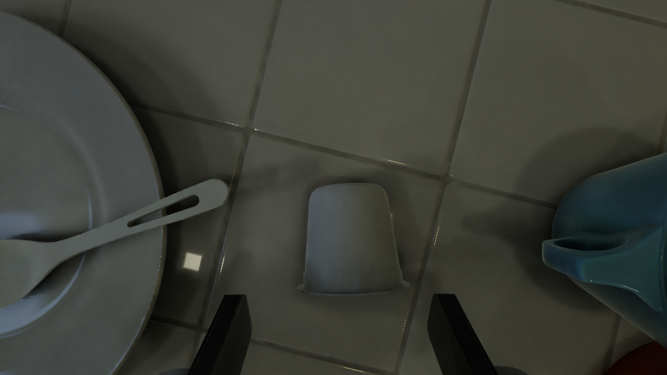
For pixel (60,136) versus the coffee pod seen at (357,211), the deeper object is pixel (60,136).
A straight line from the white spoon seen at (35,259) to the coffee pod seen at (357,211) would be 6.3 inches long.
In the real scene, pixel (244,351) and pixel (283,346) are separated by 2.2 inches, point to point.
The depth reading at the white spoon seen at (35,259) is 5.4 inches.
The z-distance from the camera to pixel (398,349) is 6.0 inches.
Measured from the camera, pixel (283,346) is 6.0 inches away.
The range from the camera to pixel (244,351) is 4.1 inches.
